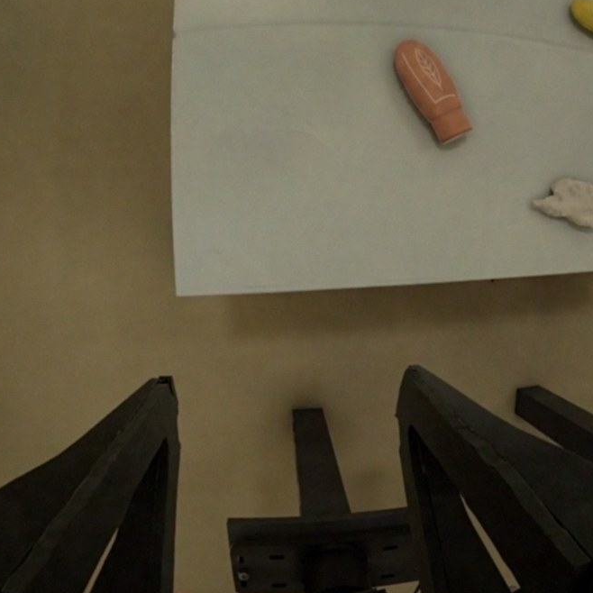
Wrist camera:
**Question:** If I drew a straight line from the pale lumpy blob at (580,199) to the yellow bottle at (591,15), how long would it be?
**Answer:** 22.1 cm

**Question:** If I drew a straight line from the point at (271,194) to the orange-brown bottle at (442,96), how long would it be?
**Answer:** 17.4 cm

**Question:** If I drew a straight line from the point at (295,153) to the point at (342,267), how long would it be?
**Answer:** 10.8 cm

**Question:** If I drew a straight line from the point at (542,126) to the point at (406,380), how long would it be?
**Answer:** 40.9 cm

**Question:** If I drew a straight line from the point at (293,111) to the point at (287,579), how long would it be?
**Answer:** 44.8 cm

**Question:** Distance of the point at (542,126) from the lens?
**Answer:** 37.2 cm

